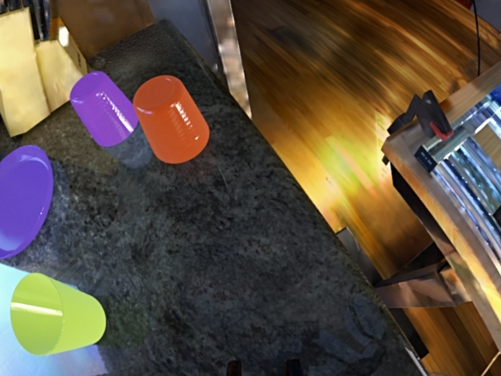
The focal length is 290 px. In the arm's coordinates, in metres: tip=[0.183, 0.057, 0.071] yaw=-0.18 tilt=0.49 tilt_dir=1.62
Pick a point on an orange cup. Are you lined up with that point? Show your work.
Orange cup: at (171, 108)
Spot straight below the gripper: (271, 348)
Gap right in the image ≈ -0.088 m
Gap up in the image ≈ 0.219 m
Image right, in the arm's axes = (cos(yaw), sin(yaw)) = (cos(-0.18), sin(-0.18)) = (0.984, -0.179)
Image up, in the arm's axes = (-sin(yaw), cos(yaw)) = (0.179, 0.984)
Move = gap right × image right + gap up × image up = -0.088 × (0.984, -0.179) + 0.219 × (0.179, 0.984) = (-0.047, 0.231) m
New position = tip + move = (0.183, 0.057) + (-0.047, 0.231) = (0.136, 0.288) m
Length of the move = √((-0.047)² + 0.231²) = 0.236 m
Lined up (within 0.02 m)? 0.236 ≥ 0.02, so no
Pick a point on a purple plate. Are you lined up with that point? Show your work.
Purple plate: at (15, 225)
Spot straight below the gripper: (271, 348)
Gap right in the image ≈ -0.366 m
Gap up in the image ≈ 0.117 m
Image right, in the arm's axes = (cos(yaw), sin(yaw)) = (cos(-0.18), sin(-0.18)) = (0.984, -0.179)
Image up, in the arm's axes = (-sin(yaw), cos(yaw)) = (0.179, 0.984)
Move = gap right × image right + gap up × image up = -0.366 × (0.984, -0.179) + 0.117 × (0.179, 0.984) = (-0.339, 0.181) m
New position = tip + move = (0.183, 0.057) + (-0.339, 0.181) = (-0.156, 0.238) m
Length of the move = √((-0.339)² + 0.181²) = 0.384 m
Lined up (within 0.02 m)? 0.384 ≥ 0.02, so no
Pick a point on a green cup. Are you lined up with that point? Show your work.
Green cup: at (52, 317)
Spot straight below the gripper: (271, 348)
Gap right in the image ≈ -0.230 m
Gap up in the image ≈ 0.006 m
Image right, in the arm's axes = (cos(yaw), sin(yaw)) = (cos(-0.18), sin(-0.18)) = (0.984, -0.179)
Image up, in the arm's axes = (-sin(yaw), cos(yaw)) = (0.179, 0.984)
Move = gap right × image right + gap up × image up = -0.230 × (0.984, -0.179) + 0.006 × (0.179, 0.984) = (-0.225, 0.047) m
New position = tip + move = (0.183, 0.057) + (-0.225, 0.047) = (-0.042, 0.104) m
Length of the move = √((-0.225)² + 0.047²) = 0.230 m
Lined up (within 0.02 m)? 0.230 ≥ 0.02, so no
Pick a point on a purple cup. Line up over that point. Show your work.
Purple cup: at (101, 104)
Spot straight below the gripper: (271, 348)
Gap right in the image ≈ -0.192 m
Gap up in the image ≈ 0.254 m
Image right, in the arm's axes = (cos(yaw), sin(yaw)) = (cos(-0.18), sin(-0.18)) = (0.984, -0.179)
Image up, in the arm's axes = (-sin(yaw), cos(yaw)) = (0.179, 0.984)
Move = gap right × image right + gap up × image up = -0.192 × (0.984, -0.179) + 0.254 × (0.179, 0.984) = (-0.143, 0.284) m
New position = tip + move = (0.183, 0.057) + (-0.143, 0.284) = (0.040, 0.341) m
Length of the move = √((-0.143)² + 0.284²) = 0.318 m
Already lined up (within 0.02 m)? 0.318 ≥ 0.02, so no
